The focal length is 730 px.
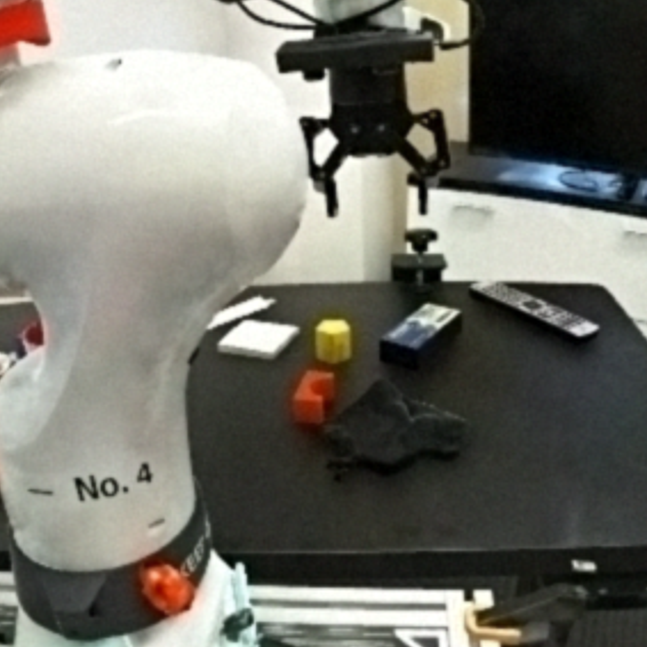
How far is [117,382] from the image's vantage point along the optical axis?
0.308 meters

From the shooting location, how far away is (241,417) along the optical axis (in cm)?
76.9

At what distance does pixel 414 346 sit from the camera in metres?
0.841

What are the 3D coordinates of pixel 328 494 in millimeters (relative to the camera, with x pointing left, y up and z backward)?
(-5, -153, -642)

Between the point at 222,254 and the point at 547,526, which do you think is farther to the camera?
the point at 547,526

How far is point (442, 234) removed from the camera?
2.273m

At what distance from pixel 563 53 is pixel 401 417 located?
1706 millimetres

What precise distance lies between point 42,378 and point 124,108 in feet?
0.414

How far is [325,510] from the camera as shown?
0.621 metres

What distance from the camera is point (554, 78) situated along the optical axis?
6.749 ft

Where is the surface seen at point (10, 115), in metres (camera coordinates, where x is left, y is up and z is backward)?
(0.120, 0.087, -0.265)

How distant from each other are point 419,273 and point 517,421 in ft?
1.205

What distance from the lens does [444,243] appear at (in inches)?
89.86

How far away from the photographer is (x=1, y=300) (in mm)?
1651

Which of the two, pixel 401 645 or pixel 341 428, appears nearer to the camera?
pixel 401 645

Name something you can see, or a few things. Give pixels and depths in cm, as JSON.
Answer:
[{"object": "remote control", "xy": [568, 332], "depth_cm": 89.6}, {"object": "black table clamp", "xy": [405, 264], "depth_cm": 105.3}, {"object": "whiteboard eraser box", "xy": [408, 339], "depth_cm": 85.8}, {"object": "black cloth bag", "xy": [403, 421], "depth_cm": 71.0}]

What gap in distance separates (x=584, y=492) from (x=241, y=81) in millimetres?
513
